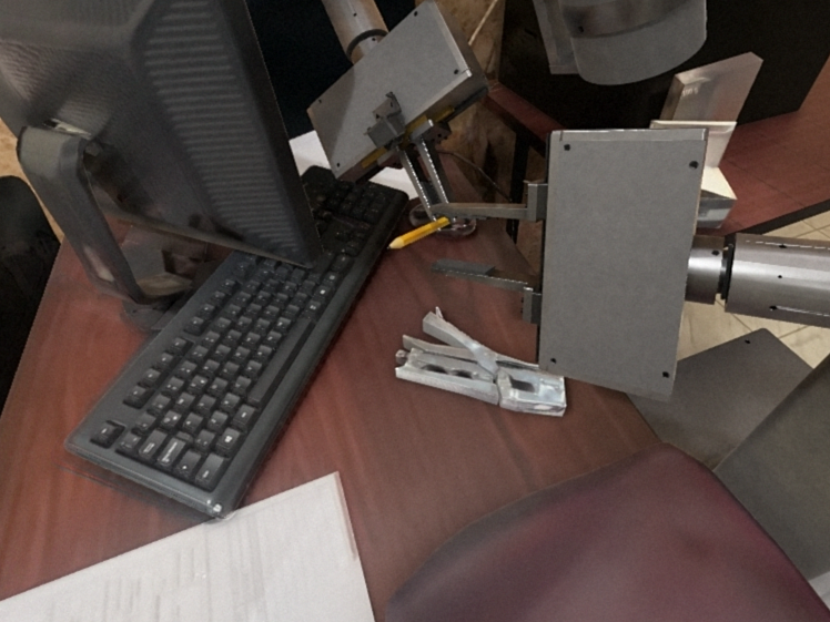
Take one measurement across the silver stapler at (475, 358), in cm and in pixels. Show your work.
Real span ≈ 16.6 cm
Edge pixels: (402, 338), (563, 384)
Span in pixels = √((563 − 402)² + (384 − 338)²) = 167 px
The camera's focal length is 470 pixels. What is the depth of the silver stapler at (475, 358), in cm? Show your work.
Distance from the camera = focal length × real span / span in pixels = 470 × 16.6 / 167 = 46.7 cm
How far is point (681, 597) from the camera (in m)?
0.289
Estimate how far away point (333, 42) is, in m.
0.681
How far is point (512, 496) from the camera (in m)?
0.396
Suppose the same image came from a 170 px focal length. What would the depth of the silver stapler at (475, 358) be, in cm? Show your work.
Distance from the camera = focal length × real span / span in pixels = 170 × 16.6 / 167 = 16.9 cm
